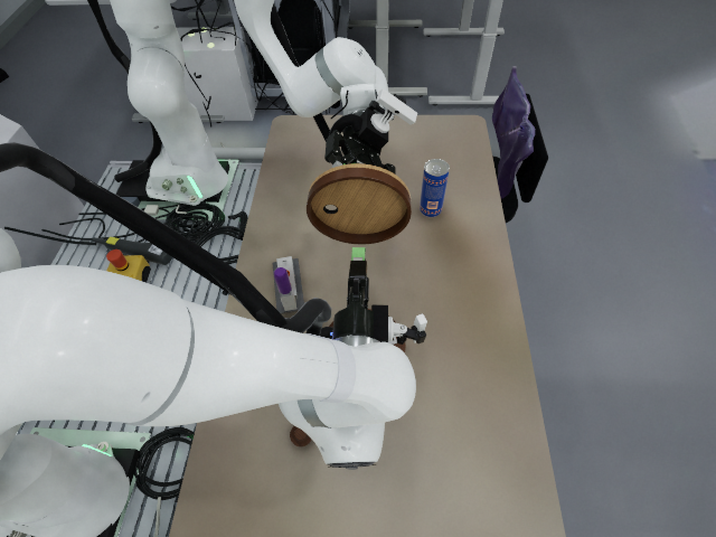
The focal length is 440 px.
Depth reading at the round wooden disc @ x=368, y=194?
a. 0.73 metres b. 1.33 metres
a. 0.73 metres
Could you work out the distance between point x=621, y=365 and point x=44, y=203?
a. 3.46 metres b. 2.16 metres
b. 2.16 metres
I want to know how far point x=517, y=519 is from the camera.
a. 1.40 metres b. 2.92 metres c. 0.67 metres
c. 0.67 metres
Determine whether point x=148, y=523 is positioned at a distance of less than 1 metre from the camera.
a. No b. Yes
b. Yes
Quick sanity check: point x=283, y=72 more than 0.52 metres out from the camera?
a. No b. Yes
b. Yes
